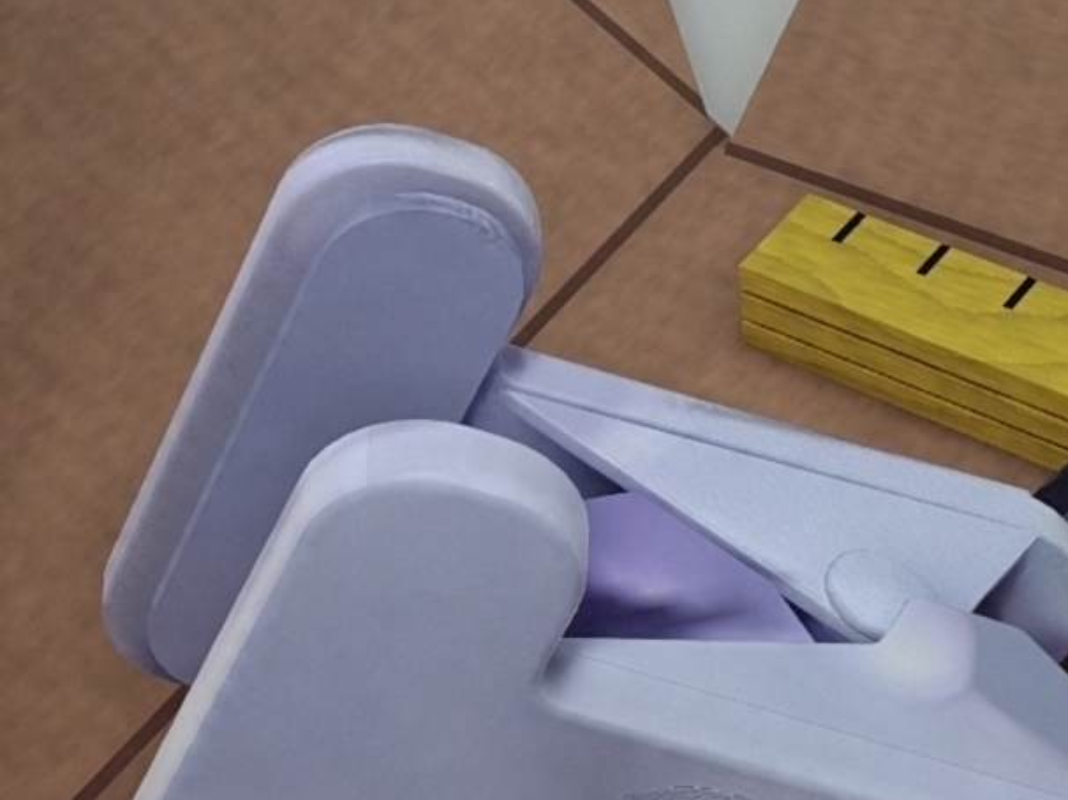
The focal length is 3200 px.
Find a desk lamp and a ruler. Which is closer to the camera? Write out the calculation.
Desk lamp: at (823, 703), depth ~ 28.7 cm
Ruler: at (959, 339), depth ~ 37.6 cm
Depths: 28.7 < 37.6
Answer: desk lamp
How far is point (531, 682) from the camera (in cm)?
27.0
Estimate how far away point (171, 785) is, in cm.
27.9
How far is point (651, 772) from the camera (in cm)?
27.9
